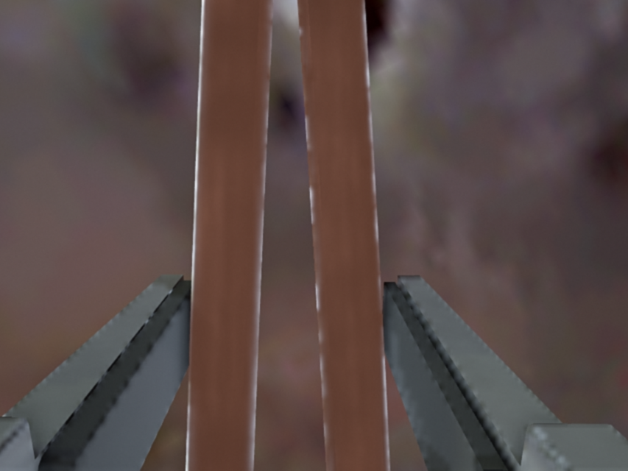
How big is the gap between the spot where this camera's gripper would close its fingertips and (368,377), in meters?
0.018

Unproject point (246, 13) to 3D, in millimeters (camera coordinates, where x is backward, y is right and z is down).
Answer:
(-64, -10, -33)

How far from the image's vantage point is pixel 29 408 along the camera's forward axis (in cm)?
4.1

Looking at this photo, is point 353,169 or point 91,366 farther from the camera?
point 353,169

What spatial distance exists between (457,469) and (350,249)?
1.43 inches

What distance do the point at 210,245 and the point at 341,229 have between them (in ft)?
0.070

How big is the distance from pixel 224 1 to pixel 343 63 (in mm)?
21

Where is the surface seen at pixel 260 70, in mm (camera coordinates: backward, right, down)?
(-67, -8, -26)

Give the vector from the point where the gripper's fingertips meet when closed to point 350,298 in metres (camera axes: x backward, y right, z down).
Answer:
(0.009, 0.010, -0.004)

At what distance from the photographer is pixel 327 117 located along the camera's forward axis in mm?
71

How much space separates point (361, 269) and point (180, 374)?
0.034 metres

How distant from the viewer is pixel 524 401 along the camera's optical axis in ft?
0.145

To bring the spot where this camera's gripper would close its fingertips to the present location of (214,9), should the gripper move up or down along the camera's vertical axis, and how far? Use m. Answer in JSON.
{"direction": "up", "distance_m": 0.048}

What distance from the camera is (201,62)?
6.7 centimetres

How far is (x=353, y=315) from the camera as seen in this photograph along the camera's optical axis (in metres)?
0.072

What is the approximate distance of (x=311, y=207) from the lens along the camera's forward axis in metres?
0.076

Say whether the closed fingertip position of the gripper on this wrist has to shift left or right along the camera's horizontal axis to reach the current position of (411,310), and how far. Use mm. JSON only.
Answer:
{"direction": "right", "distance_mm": 19}

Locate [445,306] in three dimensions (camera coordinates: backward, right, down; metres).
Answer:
(-0.067, 0.020, 0.011)

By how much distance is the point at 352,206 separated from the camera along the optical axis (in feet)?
0.234

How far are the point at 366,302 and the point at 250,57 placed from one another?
4.3 centimetres

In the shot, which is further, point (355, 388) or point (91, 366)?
point (355, 388)

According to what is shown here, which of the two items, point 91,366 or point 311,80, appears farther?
point 311,80

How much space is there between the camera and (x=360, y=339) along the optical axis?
2.85 inches

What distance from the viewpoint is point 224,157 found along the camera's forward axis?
6.4cm
